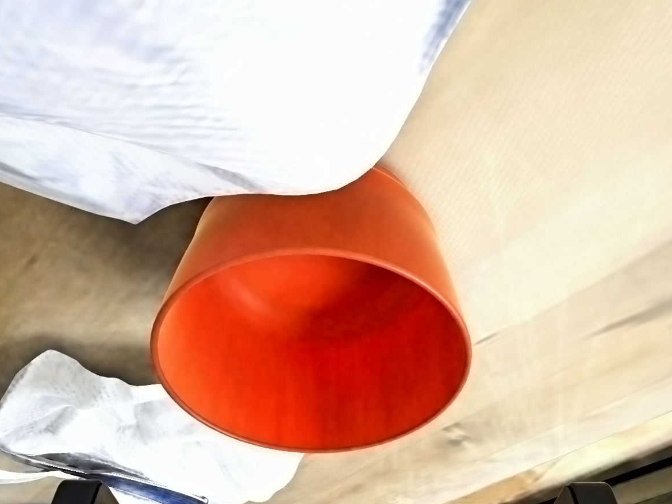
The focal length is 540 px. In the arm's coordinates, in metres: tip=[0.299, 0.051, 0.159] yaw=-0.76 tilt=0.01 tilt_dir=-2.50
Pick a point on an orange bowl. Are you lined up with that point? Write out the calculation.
Orange bowl: at (333, 328)
Spot straight below the gripper: (338, 261)
Gap right in the picture ≈ -0.001 m
Gap up in the picture ≈ -0.026 m
Picture right, in the arm's axes = (cos(yaw), sin(yaw)) = (cos(-0.76), sin(-0.76)) = (0.725, -0.689)
Picture up, in the arm's axes = (-sin(yaw), cos(yaw)) = (0.689, 0.725)
Move = gap right × picture right + gap up × picture up = -0.001 × (0.725, -0.689) + (-0.026) × (0.689, 0.725) = (-0.019, -0.018) m
Target = tip + move = (0.299, 0.051) + (-0.019, -0.018) = (0.280, 0.033) m
Length of the move = √((-0.019)² + (-0.018)²) = 0.026 m
Lined up (within 0.02 m)? 0.026 ≥ 0.02, so no
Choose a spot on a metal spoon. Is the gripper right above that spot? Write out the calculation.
Metal spoon: at (191, 503)
Spot straight below the gripper: (338, 261)
Gap right in the picture ≈ -0.074 m
Gap up in the picture ≈ -0.159 m
Picture right, in the arm's axes = (cos(yaw), sin(yaw)) = (cos(-0.76), sin(-0.76)) = (0.725, -0.689)
Picture up, in the arm's axes = (-sin(yaw), cos(yaw)) = (0.689, 0.725)
Move = gap right × picture right + gap up × picture up = -0.074 × (0.725, -0.689) + (-0.159) × (0.689, 0.725) = (-0.163, -0.064) m
Target = tip + move = (0.299, 0.051) + (-0.163, -0.064) = (0.136, -0.013) m
Length of the move = √((-0.163)² + (-0.064)²) = 0.175 m
Lined up (within 0.02 m)? 0.175 ≥ 0.02, so no
